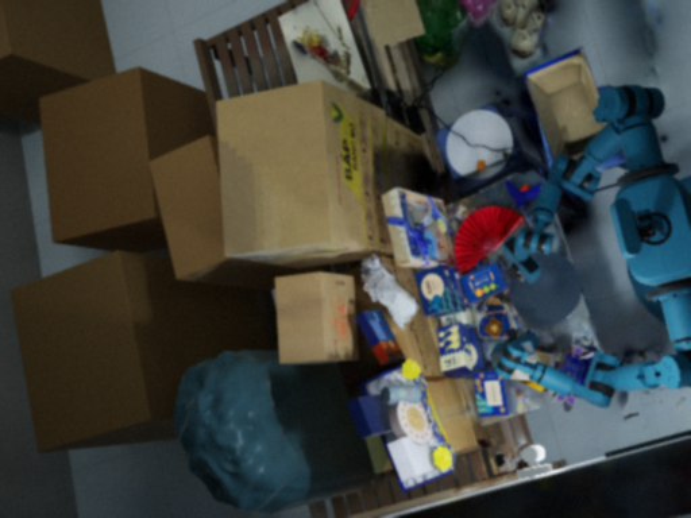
Prompt: Which one is more distant from the lens: the carton at column 324, row 325 or the point at column 475, row 12? Reply in plain English.
Response: The point at column 475, row 12 is further.

Prompt: what is distance of the point at column 373, row 379 to the camera
Measure in m. Reply in plain English.
Response: Somewhere near 3.65 m.

Prompt: I'd like to know the distance between the blue box at column 498, row 386 and the carton at column 324, row 325. Measure in m. Reply in plain English.
Response: The distance is about 0.65 m.

Prompt: What depth does the camera see the red paper fan at column 477, row 234 at? Measure in m. Reply in plain English.
Response: The depth is 4.05 m.

